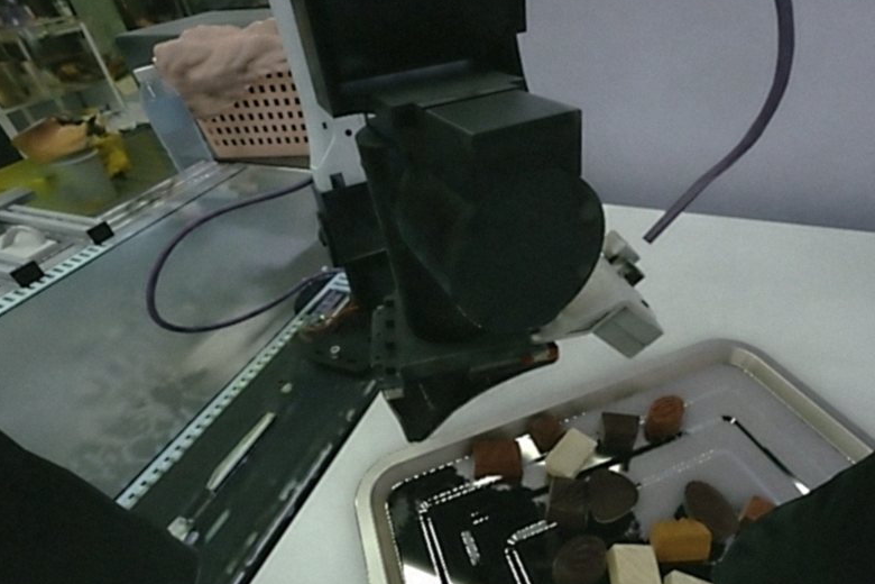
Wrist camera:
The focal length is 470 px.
Is the gripper more to the left than the point at (353, 425) is? Answer yes or no.
Answer: no
What direction, left or right, puts the gripper in line with the dark oval chocolate at (720, 511)?
Answer: Right, no doubt.
At what distance from the camera does the dark square chocolate at (562, 507) appear in centimetres?
Answer: It's 30.2 centimetres away.
